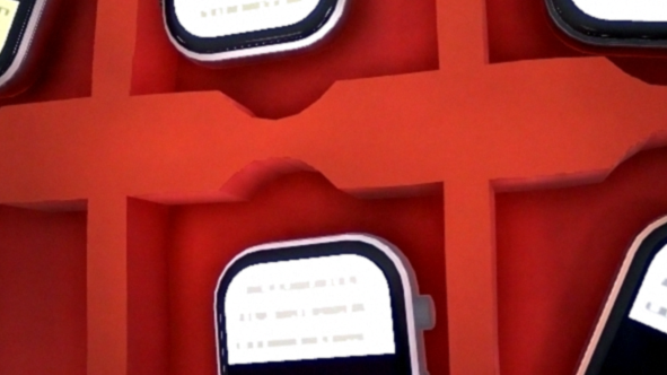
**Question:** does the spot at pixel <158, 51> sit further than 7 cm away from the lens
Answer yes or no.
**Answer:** yes

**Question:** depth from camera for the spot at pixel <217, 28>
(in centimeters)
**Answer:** Depth: 15.3 cm.

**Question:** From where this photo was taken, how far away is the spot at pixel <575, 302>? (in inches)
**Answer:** About 5.5 in from the camera.

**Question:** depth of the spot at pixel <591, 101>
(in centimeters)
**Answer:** Approximately 12.7 cm.

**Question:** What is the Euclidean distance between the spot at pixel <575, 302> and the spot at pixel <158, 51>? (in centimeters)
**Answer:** About 10.1 cm apart.

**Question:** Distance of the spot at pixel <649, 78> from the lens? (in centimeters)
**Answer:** About 14.2 cm from the camera.

